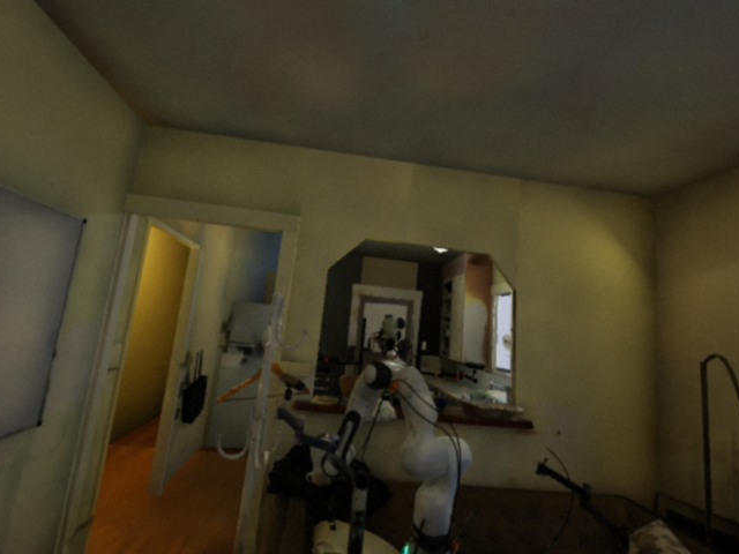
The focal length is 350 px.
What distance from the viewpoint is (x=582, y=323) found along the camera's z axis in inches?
86.29

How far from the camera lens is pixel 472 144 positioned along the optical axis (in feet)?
6.303

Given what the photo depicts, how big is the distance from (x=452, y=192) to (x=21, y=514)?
2.640m

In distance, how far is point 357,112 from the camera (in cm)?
171.9

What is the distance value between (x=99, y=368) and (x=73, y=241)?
0.708 m

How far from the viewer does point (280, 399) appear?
6.227 feet

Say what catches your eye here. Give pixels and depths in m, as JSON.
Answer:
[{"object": "rectangular tray", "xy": [491, 413], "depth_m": 1.887}, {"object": "white coat rack", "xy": [258, 416], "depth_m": 1.386}]

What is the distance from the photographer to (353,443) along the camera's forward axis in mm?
1920

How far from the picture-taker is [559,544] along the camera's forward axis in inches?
69.66

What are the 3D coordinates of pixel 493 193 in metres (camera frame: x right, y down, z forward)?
(0.780, -0.529, 2.232)

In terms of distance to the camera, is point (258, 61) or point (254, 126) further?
point (254, 126)

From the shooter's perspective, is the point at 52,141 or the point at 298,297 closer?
the point at 52,141

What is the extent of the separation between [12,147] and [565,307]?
9.038ft

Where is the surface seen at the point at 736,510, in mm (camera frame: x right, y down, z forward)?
(1762, 1127, 1750)

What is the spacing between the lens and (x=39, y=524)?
153.2cm

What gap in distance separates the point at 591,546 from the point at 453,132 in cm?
220.3

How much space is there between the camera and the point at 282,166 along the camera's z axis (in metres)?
2.075
